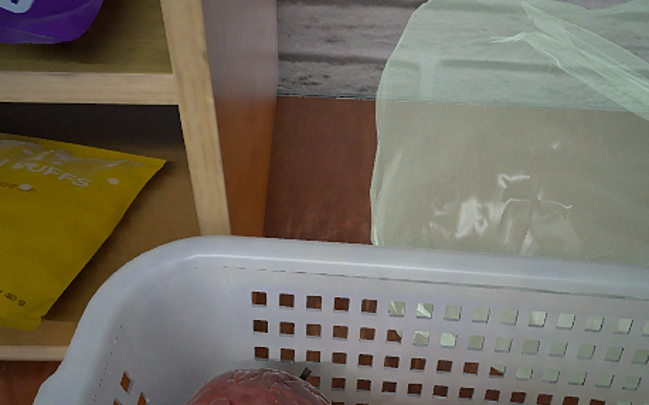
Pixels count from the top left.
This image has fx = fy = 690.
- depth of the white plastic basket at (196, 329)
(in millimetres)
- Approximately 264 mm.
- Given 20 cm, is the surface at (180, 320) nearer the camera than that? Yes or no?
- No
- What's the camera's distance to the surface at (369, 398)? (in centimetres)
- 28.0 cm, roughly.
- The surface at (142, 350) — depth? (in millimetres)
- Approximately 246 mm.
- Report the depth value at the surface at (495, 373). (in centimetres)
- 33.8 cm, roughly.
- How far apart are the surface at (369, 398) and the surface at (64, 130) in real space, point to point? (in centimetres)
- Just about 27.0 cm.
